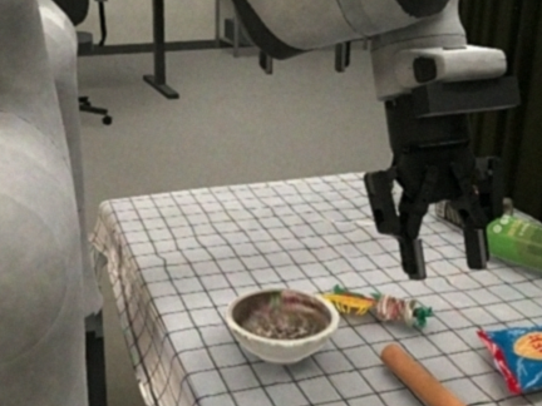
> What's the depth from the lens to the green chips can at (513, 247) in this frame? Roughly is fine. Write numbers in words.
Forty-six inches.
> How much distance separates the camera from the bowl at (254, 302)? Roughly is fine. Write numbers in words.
Thirty-eight inches.
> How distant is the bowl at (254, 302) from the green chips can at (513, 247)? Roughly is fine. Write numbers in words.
Seventeen inches.
